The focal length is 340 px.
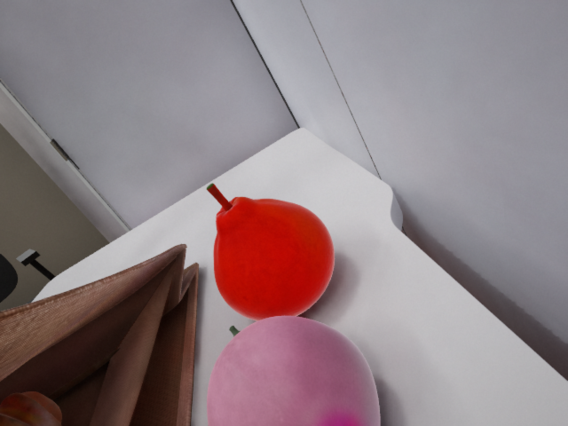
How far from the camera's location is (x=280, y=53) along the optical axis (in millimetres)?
452

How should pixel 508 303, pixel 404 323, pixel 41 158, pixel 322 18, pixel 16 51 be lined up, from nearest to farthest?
pixel 404 323, pixel 508 303, pixel 322 18, pixel 16 51, pixel 41 158

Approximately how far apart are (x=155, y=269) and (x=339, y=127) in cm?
24.4

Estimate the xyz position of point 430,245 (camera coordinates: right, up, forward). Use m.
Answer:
(0.127, -0.028, 0.296)

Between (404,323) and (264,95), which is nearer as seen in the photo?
(404,323)

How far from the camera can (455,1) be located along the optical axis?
0.11 metres

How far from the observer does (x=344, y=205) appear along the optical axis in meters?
0.32

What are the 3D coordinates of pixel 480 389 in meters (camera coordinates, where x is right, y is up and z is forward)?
(0.081, -0.072, 0.140)

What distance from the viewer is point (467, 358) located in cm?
15.3

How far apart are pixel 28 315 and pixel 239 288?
0.10 meters

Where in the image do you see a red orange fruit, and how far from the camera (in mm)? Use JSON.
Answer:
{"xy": [255, 242], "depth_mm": 202}

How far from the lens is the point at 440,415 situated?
14.0 centimetres

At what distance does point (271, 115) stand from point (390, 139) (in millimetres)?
483

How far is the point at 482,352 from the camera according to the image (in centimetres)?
15.2

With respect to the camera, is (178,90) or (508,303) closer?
(508,303)

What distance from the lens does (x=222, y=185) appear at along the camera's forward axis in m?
0.61

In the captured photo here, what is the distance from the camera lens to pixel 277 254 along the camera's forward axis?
0.20 metres

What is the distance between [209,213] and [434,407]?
420 millimetres
